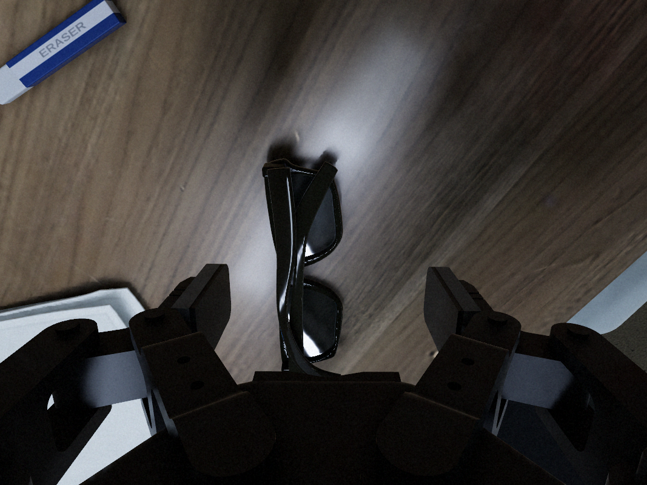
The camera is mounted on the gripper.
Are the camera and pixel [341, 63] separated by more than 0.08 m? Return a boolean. true
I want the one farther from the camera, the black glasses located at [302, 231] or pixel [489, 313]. the black glasses located at [302, 231]
